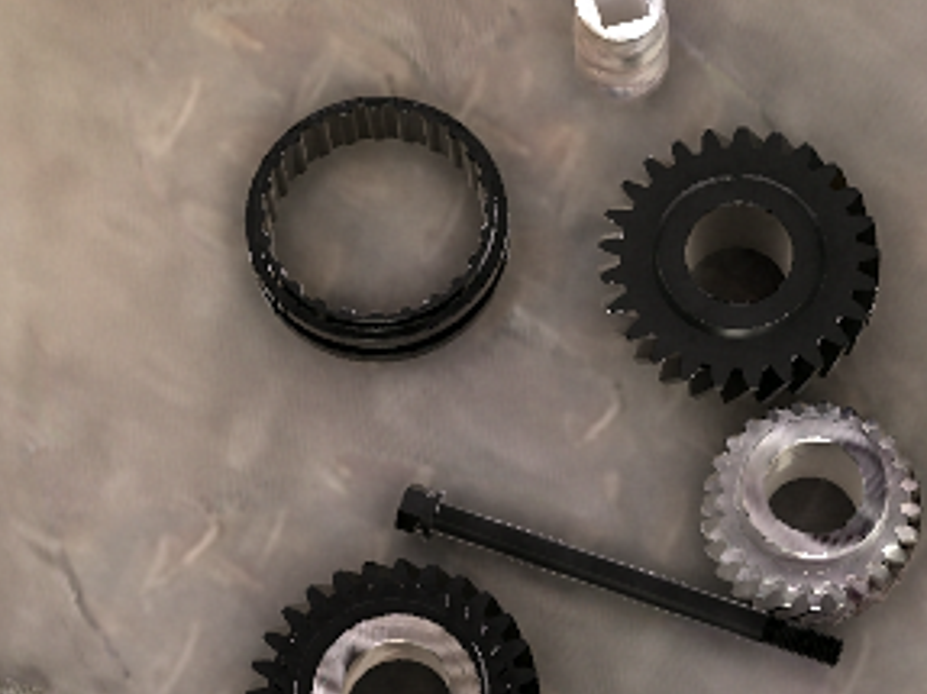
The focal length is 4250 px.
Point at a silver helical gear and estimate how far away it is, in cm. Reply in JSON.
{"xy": [873, 456], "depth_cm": 103.2}
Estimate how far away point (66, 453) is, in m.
1.067
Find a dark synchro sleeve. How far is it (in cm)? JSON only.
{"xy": [331, 330], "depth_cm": 105.9}
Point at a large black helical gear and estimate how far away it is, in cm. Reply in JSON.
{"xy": [683, 324], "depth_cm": 104.6}
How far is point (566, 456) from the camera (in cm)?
106.5
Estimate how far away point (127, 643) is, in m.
1.051
